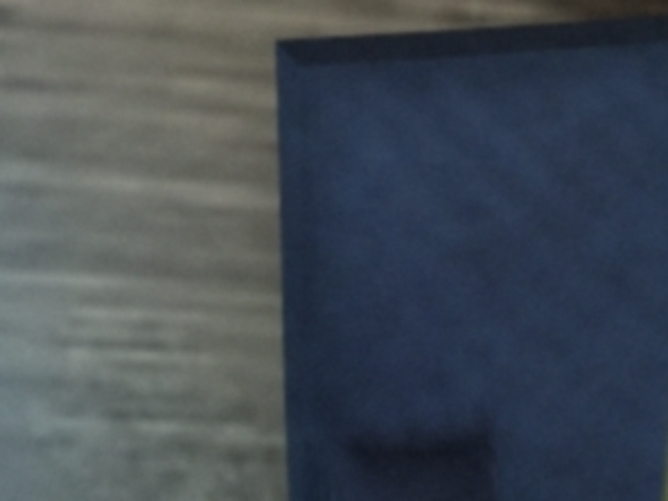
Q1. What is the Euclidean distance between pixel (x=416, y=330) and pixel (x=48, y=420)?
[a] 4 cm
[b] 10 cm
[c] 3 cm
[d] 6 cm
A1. d

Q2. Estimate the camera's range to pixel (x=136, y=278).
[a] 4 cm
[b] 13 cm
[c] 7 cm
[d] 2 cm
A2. b

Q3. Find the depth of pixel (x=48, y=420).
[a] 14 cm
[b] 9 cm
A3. a

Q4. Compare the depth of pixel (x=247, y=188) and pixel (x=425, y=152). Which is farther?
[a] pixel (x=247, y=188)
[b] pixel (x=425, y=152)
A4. a

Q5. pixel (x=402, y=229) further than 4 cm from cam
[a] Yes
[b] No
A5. a

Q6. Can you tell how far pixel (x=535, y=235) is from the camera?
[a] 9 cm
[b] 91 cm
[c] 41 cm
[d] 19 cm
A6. a

